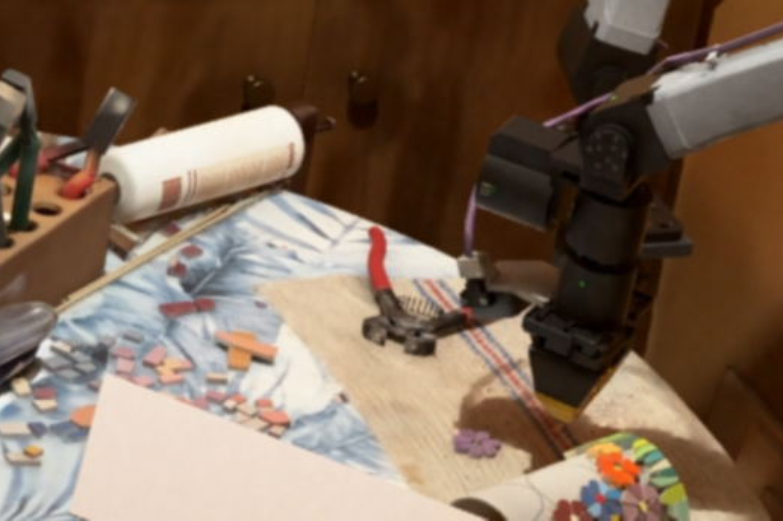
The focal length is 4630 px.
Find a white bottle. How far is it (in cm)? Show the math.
Position in the image: (253, 138)
Edge pixels: (201, 126), (220, 196)
Span in pixels = sqrt((220 - 201)^2 + (196 - 126)^2) = 73 px
True span: about 6.0 cm
Depth = focal length * true span / span in pixels = 4630 * 6.0 / 73 = 380.5 cm
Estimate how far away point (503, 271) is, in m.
3.509
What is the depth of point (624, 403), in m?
3.631
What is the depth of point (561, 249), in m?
3.964
